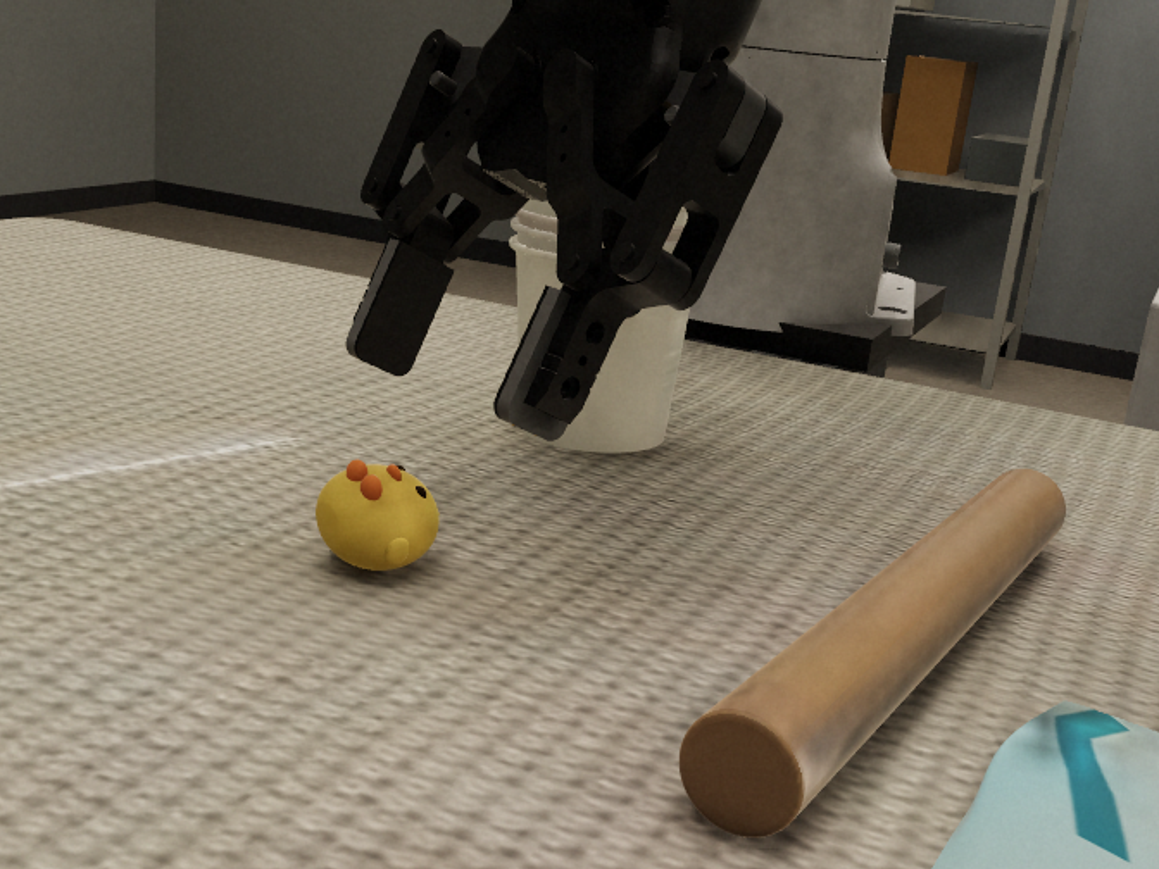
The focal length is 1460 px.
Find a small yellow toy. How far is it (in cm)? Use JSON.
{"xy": [387, 523], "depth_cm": 41.4}
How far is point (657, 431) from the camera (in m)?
0.57
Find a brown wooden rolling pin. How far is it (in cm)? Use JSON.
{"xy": [813, 706], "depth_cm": 31.5}
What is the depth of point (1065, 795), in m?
0.33
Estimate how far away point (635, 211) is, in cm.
37.2
